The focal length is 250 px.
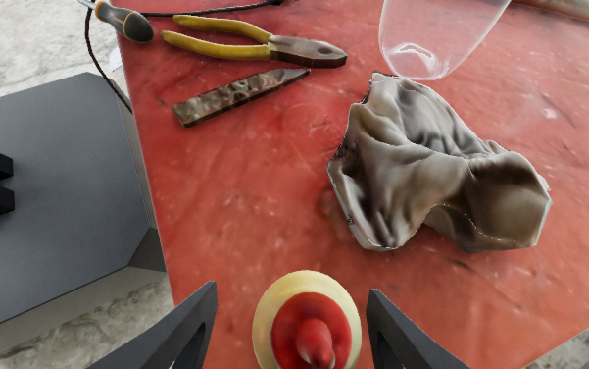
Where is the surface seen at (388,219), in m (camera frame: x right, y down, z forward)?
(0.058, 0.021, 0.156)

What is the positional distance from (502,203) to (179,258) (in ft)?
0.65

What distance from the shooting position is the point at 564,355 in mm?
706

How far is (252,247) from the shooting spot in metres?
0.17

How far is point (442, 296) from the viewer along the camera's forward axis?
6.45 inches

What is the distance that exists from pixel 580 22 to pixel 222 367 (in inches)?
18.81

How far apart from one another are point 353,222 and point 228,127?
5.02 inches

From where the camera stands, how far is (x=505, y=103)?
227mm

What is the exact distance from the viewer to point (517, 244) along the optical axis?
0.14 meters

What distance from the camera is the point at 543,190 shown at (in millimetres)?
139

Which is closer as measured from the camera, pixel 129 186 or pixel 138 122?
pixel 138 122

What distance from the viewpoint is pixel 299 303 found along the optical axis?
3.00 inches

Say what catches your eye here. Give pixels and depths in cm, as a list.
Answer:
- crumpled grey rag (486, 200): 14.6 cm
- clear tapered container (442, 16): 17.9 cm
- mottled blade (193, 114): 20.7 cm
- yellow handled pliers (321, 58): 22.9 cm

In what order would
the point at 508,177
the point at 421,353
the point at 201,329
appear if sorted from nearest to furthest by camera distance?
the point at 421,353
the point at 201,329
the point at 508,177

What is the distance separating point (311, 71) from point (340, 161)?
11.4cm

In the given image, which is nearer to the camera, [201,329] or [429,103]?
[201,329]

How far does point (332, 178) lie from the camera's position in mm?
168

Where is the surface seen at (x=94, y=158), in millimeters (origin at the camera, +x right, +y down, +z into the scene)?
(-497, -66, 620)
